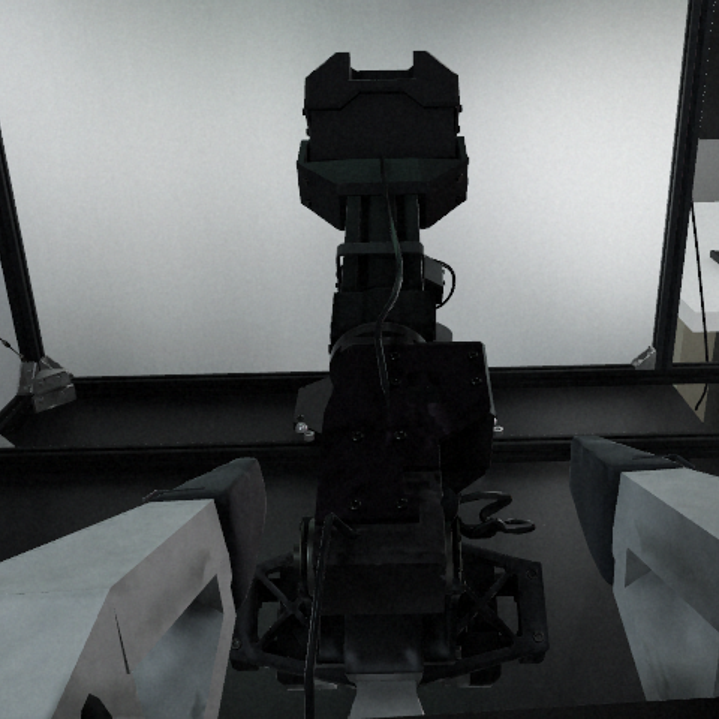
**Question:** Sideways and up-down adjustment to point the claw at pixel column 454, row 478?
a) 2.1 centimetres to the right and 9.2 centimetres up
b) 2.1 centimetres to the right and 9.2 centimetres down
c) 2.1 centimetres to the left and 9.2 centimetres up
d) 2.1 centimetres to the left and 9.2 centimetres down
**Answer:** b)

**Question:** How far must the end effector move forward until its tips are level with pixel column 454, row 478?
a) 13.6 centimetres
b) 7.4 centimetres
**Answer:** a)

**Question:** From this vantage point, how far off is pixel column 370, row 179?
a) 24.2 centimetres
b) 88.1 centimetres
c) 46.1 centimetres
d) 12.7 centimetres
**Answer:** c)

**Question:** Based on this wrist cam shot, is pixel column 370, row 179 left of where the TCP is now?
a) Yes
b) No
**Answer:** a)

